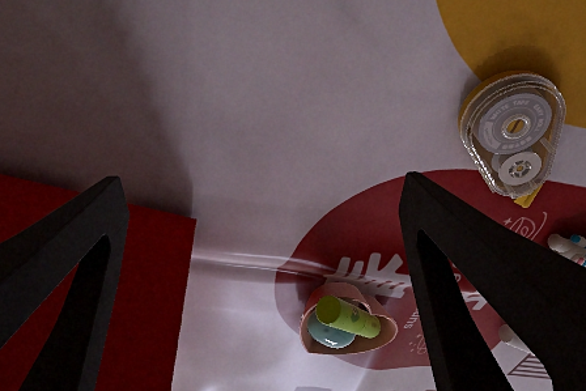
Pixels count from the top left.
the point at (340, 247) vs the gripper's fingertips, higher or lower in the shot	lower
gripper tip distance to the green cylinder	183 millimeters
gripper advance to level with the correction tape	96 millimeters
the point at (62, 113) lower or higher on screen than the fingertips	higher
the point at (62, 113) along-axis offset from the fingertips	105 millimeters
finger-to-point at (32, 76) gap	155 millimeters
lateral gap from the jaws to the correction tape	123 millimeters to the right
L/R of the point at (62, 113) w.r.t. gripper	left
